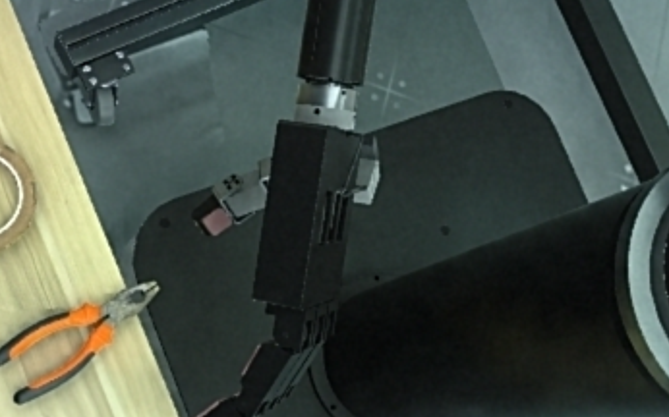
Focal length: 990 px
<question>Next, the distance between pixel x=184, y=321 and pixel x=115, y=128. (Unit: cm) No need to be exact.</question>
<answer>about 55 cm</answer>
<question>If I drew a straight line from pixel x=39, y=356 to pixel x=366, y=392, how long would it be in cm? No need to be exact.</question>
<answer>about 37 cm</answer>
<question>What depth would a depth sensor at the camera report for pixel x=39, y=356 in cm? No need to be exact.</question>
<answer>about 86 cm</answer>
